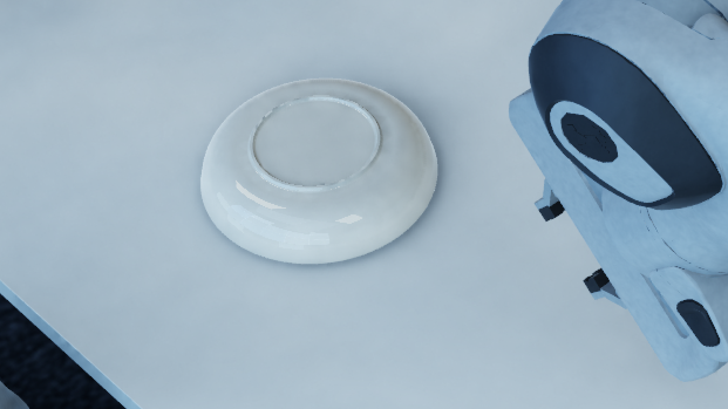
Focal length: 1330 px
(1) Tell me the width of the white plate in the real world.
Solution: 17.5 cm
(2) Compute the depth of the white plate in camera coordinates.
Solution: 98.8 cm
